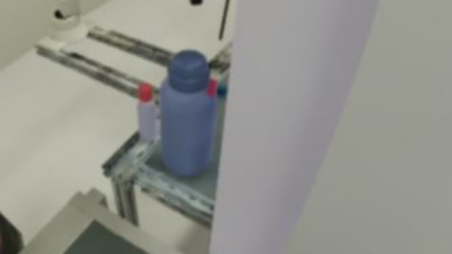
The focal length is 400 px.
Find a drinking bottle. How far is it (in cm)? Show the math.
Location: (183, 114)
Endpoints: (159, 112), (215, 112)
Size in pixels = 215 - 159 = 56 px
Physical size ≈ 8.7 cm
Depth = focal length × physical size / size in pixels = 400 × 8.7 / 56 = 62.1 cm
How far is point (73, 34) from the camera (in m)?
0.979
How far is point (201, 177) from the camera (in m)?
0.696
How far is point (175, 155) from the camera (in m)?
0.658
